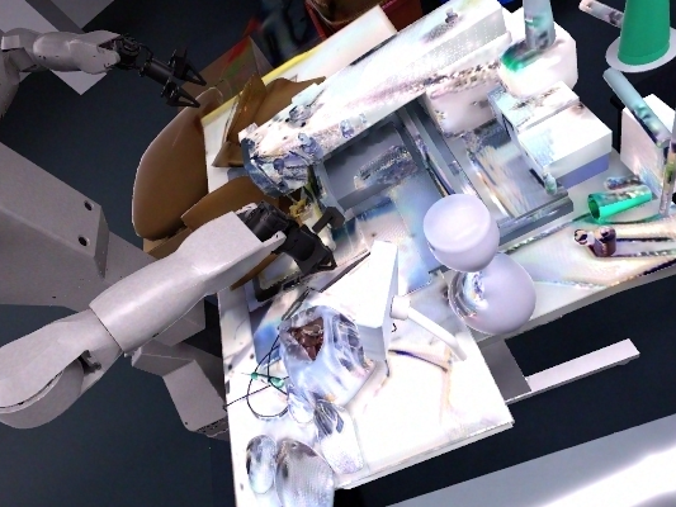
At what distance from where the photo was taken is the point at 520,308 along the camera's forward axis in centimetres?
74.0

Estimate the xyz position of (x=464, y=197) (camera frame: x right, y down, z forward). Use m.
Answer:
(0.185, -0.083, 0.652)

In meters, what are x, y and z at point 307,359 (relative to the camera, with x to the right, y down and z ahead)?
(-0.064, 0.220, 0.901)

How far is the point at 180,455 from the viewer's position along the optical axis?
6.583 feet

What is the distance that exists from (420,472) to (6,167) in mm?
1504

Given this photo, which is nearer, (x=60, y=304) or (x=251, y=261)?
(x=251, y=261)

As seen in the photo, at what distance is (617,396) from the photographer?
54.27 inches

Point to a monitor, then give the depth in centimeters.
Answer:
(378, 322), 61.3 centimeters

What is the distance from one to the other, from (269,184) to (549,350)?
112.5cm

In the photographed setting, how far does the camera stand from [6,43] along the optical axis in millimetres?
1215

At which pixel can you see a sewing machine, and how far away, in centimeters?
(473, 52), 87.7 centimeters

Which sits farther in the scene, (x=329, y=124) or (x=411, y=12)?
(x=411, y=12)

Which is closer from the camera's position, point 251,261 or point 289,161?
point 251,261

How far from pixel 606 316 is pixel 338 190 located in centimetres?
104.6

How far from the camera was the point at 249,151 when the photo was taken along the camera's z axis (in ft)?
3.192

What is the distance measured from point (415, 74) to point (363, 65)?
0.374 feet

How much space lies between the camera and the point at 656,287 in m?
1.469

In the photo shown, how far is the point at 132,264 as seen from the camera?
1209 mm

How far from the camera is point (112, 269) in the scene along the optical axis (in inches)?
44.38
